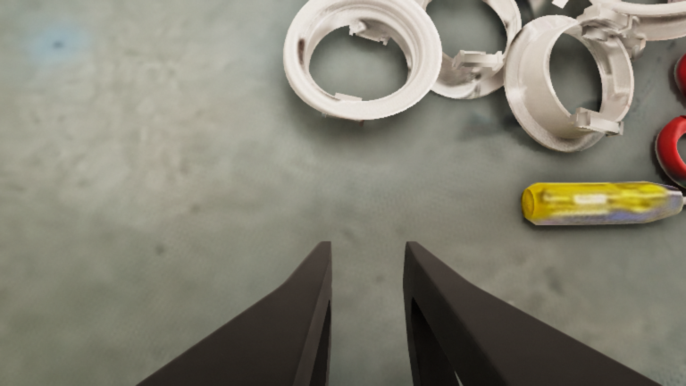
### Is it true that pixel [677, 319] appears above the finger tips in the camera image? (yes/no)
No

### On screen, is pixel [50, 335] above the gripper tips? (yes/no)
No

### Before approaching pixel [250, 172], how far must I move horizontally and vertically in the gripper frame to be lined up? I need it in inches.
left by 1.8, down by 0.8

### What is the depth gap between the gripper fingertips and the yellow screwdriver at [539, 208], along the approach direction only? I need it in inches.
3.0

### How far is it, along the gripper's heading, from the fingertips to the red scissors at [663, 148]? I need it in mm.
105

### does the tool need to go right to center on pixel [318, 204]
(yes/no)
No

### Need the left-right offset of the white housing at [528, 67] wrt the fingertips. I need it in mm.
right by 72

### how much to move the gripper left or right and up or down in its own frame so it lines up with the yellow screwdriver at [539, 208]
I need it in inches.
right by 3.0, down by 1.2

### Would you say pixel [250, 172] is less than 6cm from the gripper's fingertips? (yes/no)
No

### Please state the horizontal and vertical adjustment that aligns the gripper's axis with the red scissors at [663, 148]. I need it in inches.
right by 5.5, down by 0.6

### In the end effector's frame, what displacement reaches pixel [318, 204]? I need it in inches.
left by 0.7, down by 1.3, forward by 3.2

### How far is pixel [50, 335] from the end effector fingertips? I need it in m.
0.144

